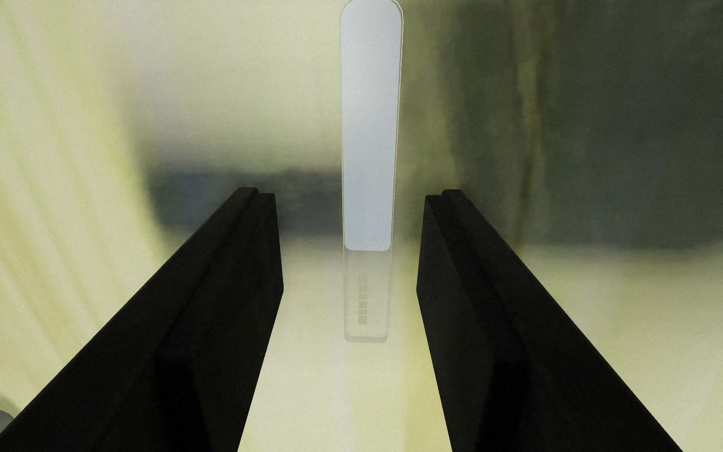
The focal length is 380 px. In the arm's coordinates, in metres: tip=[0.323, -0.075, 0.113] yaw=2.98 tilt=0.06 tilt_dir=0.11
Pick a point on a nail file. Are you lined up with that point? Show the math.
Nail file: at (367, 28)
Going straight down, the gripper lands at: (356, 204)
Offset right in the image: about 0.003 m
Offset up in the image: about 0.038 m
Image right, in the arm's axes = (cos(yaw), sin(yaw)) = (cos(2.98), sin(2.98)) = (-0.987, 0.161)
Image up, in the arm's axes = (-sin(yaw), cos(yaw)) = (-0.161, -0.987)
Move = offset right * image right + offset up * image up = 0.003 * (-0.987, 0.161) + 0.038 * (-0.161, -0.987) = (-0.009, -0.037) m
Target = tip + move = (0.323, -0.075) + (-0.009, -0.037) = (0.314, -0.112) m
Length of the move = sqrt((-0.009)^2 + (-0.037)^2) = 0.038 m
Lined up (within 0.02 m)? 0.038 >= 0.02, so no
